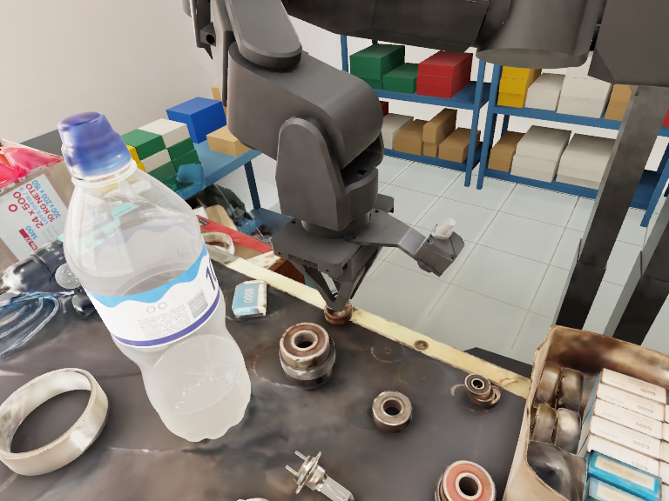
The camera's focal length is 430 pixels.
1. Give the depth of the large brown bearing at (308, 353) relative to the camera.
15.4 inches
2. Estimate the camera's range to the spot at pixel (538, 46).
18.3 inches
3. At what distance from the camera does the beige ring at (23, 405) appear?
15.9 inches
